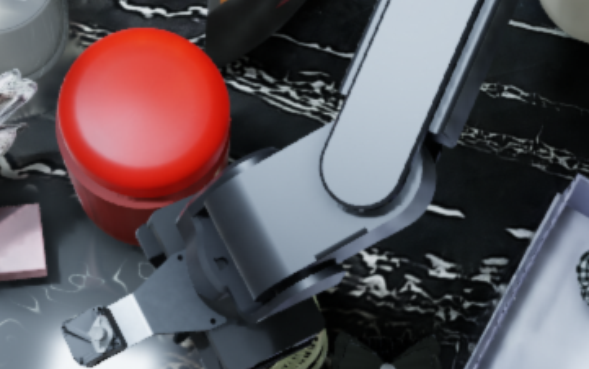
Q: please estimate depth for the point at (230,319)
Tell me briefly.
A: The z-distance from the camera to the point at (230,319) is 0.823 m.
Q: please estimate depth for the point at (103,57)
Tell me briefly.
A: The z-distance from the camera to the point at (103,57) is 0.882 m.
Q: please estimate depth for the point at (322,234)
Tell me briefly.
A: The z-distance from the camera to the point at (322,234) is 0.727 m.
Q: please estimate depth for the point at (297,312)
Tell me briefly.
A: The z-distance from the camera to the point at (297,312) is 0.836 m.
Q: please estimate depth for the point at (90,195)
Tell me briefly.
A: The z-distance from the camera to the point at (90,195) is 0.905 m.
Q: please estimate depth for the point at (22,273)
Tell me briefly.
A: The z-distance from the camera to the point at (22,273) is 0.974 m.
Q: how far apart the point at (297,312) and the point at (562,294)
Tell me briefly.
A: The distance of the point at (297,312) from the point at (562,294) is about 0.264 m.
